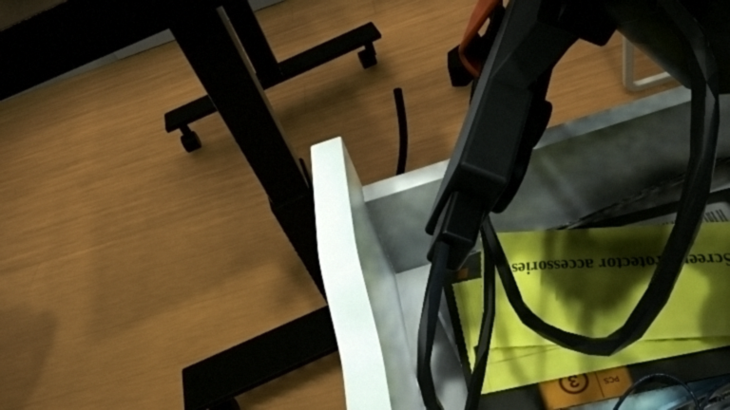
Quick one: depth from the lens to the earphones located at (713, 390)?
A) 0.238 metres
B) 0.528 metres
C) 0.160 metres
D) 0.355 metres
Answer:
A
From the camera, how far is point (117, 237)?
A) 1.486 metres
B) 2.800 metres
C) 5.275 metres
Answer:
A
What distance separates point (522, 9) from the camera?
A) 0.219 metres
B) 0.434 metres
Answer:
A
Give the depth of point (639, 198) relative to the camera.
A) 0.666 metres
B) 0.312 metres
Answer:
B
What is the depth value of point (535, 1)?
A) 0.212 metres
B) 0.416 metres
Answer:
A
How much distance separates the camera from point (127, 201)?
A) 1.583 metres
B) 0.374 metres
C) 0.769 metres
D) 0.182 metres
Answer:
A
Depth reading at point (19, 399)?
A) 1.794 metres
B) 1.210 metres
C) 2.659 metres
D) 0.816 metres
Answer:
B
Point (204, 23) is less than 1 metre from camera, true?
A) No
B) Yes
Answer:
B
